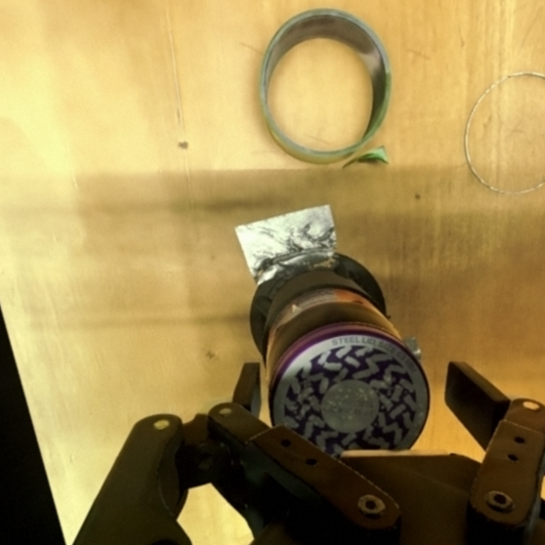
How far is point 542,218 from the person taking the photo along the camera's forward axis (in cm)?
25.0

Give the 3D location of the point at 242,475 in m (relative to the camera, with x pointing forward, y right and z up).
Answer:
(0.109, -0.010, -0.067)

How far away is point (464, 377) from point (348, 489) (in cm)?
9.0

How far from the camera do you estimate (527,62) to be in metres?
0.24

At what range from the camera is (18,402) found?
0.60 metres

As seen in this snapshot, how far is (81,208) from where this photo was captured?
0.26 m

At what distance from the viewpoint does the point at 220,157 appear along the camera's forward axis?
25.3 cm

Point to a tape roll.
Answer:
(337,20)

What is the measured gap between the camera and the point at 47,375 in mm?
278

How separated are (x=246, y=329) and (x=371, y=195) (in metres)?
0.14

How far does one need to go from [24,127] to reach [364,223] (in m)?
0.24

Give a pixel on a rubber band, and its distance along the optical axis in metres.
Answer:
(465, 148), 0.245 metres

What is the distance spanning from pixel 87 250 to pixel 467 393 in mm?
259

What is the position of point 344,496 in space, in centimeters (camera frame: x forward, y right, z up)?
(6.6, 1.5, -4.6)

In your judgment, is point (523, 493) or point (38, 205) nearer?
point (523, 493)

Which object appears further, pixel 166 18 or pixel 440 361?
pixel 440 361

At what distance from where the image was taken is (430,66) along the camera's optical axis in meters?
0.24

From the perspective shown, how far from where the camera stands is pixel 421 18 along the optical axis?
0.24 meters

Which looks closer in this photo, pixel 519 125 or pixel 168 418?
pixel 168 418
